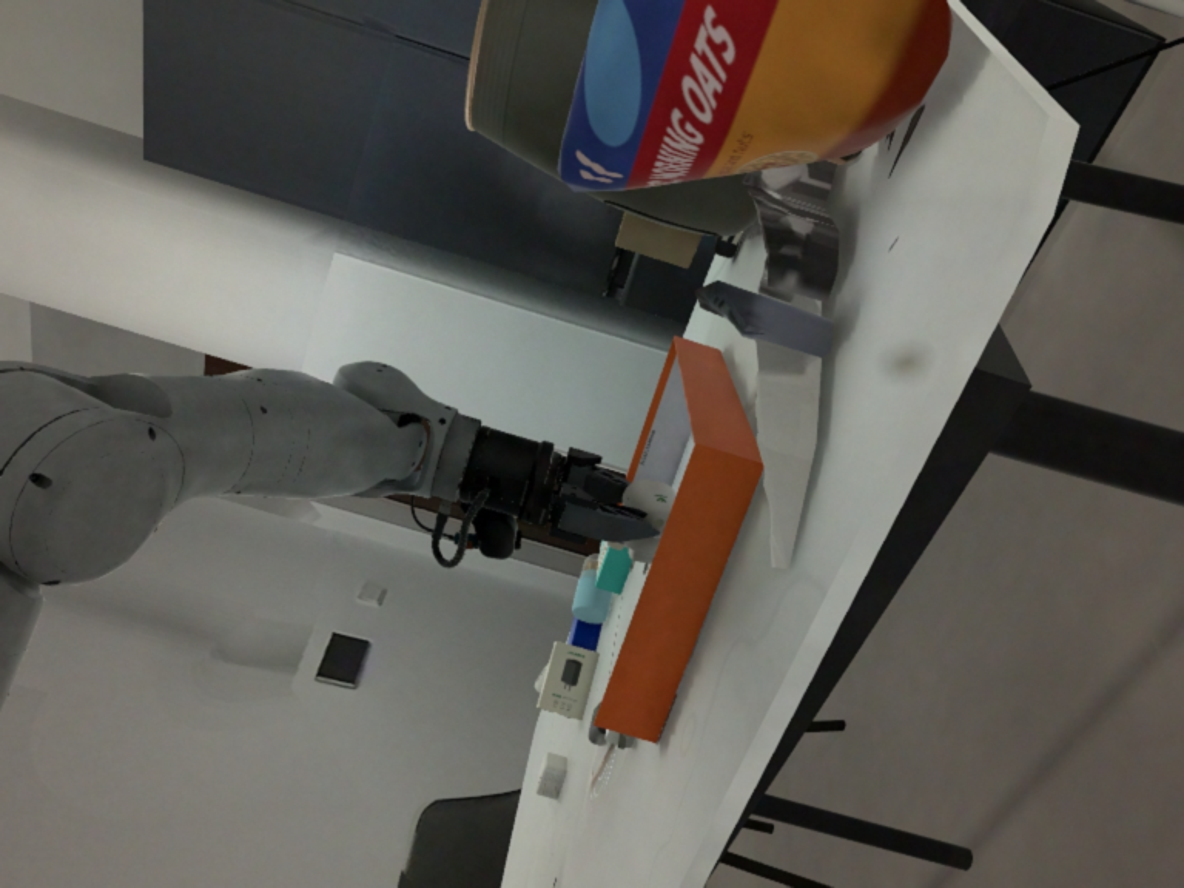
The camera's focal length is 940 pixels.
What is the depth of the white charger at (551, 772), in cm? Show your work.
Real size ≈ 4.9 cm
Opposite edges: (545, 796), (558, 753)
Size in pixels = √((558 − 545)² + (796 − 753)²) = 45 px
Depth = focal length × real size / size in pixels = 940 × 4.9 / 45 = 102.4 cm
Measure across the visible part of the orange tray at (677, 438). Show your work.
Real size ≈ 29.4 cm
Opposite edges: (608, 728), (729, 373)
Size in pixels = √((729 − 608)² + (728 − 373)²) = 375 px
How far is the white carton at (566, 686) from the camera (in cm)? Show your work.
Real size ≈ 7.6 cm
Opposite edges: (559, 713), (577, 647)
Size in pixels = √((577 − 559)² + (713 − 647)²) = 68 px
Depth = focal length × real size / size in pixels = 940 × 7.6 / 68 = 105.1 cm
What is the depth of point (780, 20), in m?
0.459
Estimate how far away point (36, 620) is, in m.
0.516
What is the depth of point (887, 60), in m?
0.441
